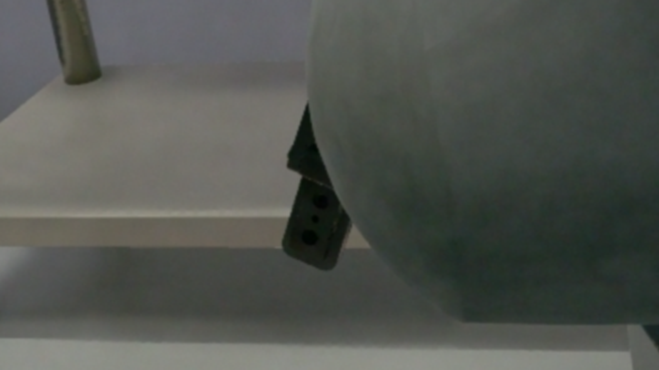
A string stretched from the spot at (249, 129) to the spot at (160, 312) would measure 0.1 metres.
The distance from the camera to the spot at (137, 345) comes out to 1.3 metres.
From the lens, the spot at (264, 327) is about 1.3 metres away.
The vector from the spot at (264, 327) to the spot at (447, 330) has a length of 0.1 metres.
The distance from the camera to the spot at (140, 280) is 1.4 metres.
Looking through the camera, the spot at (447, 330) is about 1.3 metres away.
